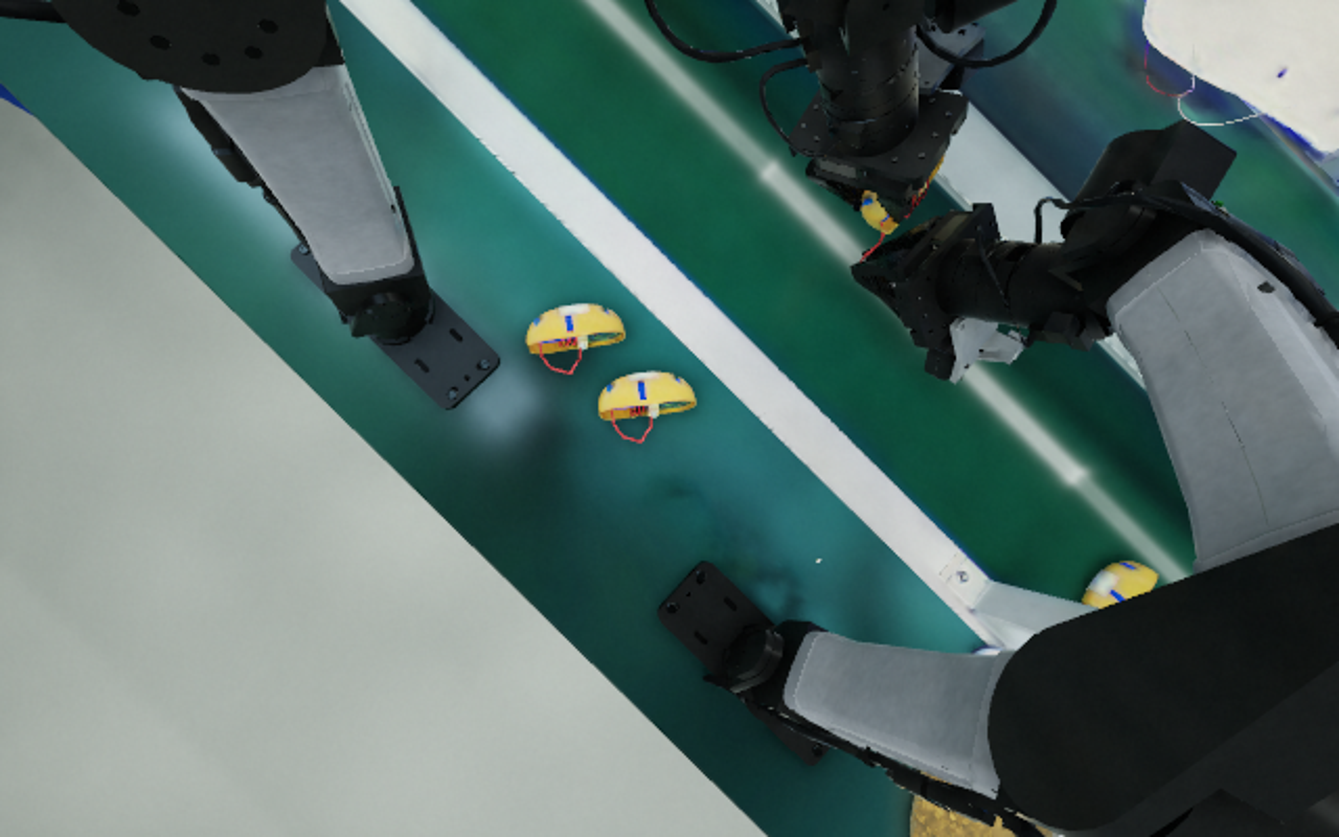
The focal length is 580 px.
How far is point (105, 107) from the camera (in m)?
0.52
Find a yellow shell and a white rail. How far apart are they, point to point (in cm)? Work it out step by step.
Yellow shell: pixel (618, 394), depth ≈ 52.0 cm
White rail: pixel (398, 30), depth ≈ 55.7 cm
Offset across the image ≈ 41.3 cm
Depth offset = 55.7 - 52.0 = 3.7 cm
Distance = sqrt(offset across the image^2 + depth offset^2) = sqrt(41.3^2 + 3.7^2) = 41.5 cm
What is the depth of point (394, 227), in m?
0.35
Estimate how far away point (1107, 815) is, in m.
0.15
